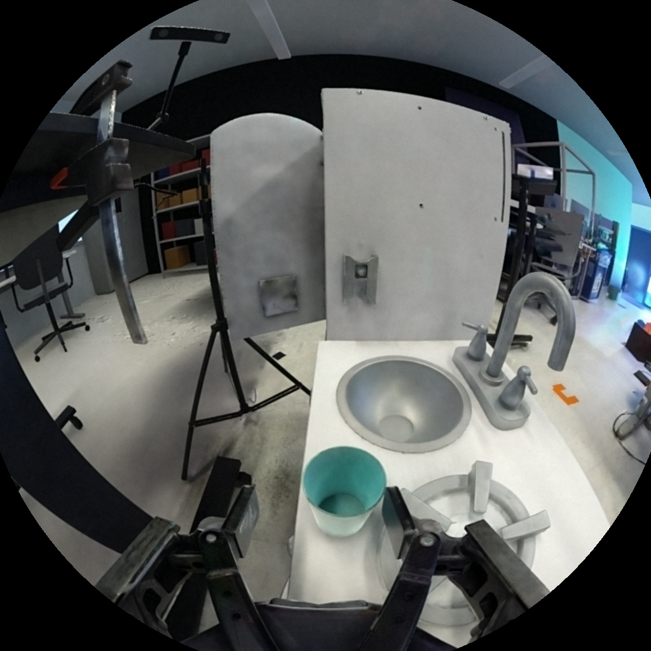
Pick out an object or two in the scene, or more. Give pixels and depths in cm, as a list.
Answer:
- grey sink bowl (428, 400): 30.5 cm
- grey faucet (564, 324): 13.4 cm
- teal cup (345, 476): 14.7 cm
- faucet handle (512, 392): 19.9 cm

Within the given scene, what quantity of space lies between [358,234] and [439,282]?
0.14m

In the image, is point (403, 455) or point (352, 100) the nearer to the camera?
point (403, 455)

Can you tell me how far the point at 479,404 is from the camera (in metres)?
0.24

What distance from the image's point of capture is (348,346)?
0.37 metres

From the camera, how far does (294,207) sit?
1.577 ft

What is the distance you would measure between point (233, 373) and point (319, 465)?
610 millimetres

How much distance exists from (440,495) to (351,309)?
27.2cm

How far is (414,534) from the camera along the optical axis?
0.07 meters

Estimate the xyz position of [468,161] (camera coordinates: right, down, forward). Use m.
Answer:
(0.204, -0.234, 0.243)

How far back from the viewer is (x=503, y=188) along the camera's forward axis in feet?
0.84

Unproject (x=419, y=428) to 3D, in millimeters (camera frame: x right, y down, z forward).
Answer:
(126, 138, 286)

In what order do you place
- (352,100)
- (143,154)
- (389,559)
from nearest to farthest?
(389,559)
(143,154)
(352,100)

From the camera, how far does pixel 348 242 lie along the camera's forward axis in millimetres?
312

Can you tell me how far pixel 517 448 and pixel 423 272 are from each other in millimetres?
264

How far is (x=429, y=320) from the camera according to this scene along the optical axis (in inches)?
14.18

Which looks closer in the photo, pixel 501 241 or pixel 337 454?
pixel 337 454

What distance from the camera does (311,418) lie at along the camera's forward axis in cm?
24.0
